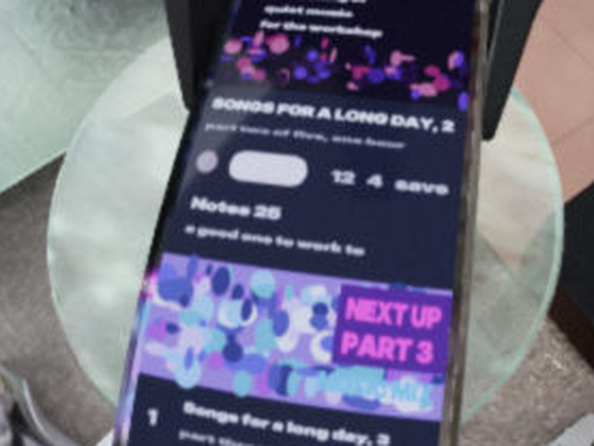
Weighing the surface at (209,202) against the surface at (299,444) for camera distance, the nearer is the surface at (299,444).
Weighing the smartphone @ (299,417) against the surface at (320,33) for camera distance, the nearer is the smartphone @ (299,417).
Weighing the surface at (496,5) against the surface at (256,389) for camera distance, the nearer is the surface at (256,389).
Weighing the surface at (134,444) against the surface at (7,20) for camera distance, the nearer is the surface at (134,444).
The vector from the surface at (209,202) to the smartphone @ (299,417) has a length of 52 millimetres.
